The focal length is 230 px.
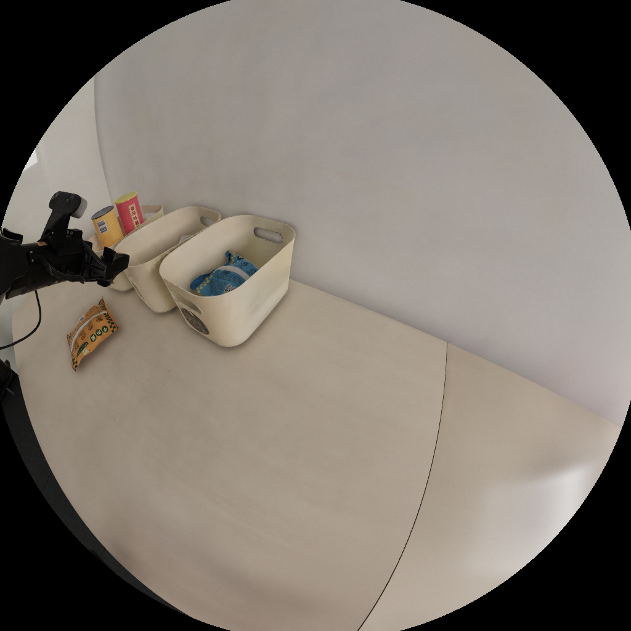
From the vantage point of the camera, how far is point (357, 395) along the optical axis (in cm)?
35.8

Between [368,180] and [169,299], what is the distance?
1.443ft

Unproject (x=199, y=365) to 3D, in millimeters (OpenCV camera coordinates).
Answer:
(-206, 89, 357)

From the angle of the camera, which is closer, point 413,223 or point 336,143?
point 336,143

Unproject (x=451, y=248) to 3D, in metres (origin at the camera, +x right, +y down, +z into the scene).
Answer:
(0.230, -0.114, 0.320)

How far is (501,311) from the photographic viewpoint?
341 mm

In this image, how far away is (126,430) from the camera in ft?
0.816

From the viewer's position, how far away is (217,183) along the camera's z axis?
415 millimetres

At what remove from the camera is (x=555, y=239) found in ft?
0.663

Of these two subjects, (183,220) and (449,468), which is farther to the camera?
(183,220)

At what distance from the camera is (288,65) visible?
19.5cm

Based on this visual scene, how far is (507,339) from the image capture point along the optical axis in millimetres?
370

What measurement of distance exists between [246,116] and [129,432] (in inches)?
23.30

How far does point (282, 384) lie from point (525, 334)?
0.519 metres

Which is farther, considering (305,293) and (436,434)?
(305,293)

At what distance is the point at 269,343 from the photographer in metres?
0.407

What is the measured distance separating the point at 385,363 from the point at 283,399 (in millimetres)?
198

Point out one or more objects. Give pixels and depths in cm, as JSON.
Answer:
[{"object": "orange snack bag", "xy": [89, 338], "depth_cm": 30.4}, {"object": "cream bin", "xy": [231, 315], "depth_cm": 31.9}]
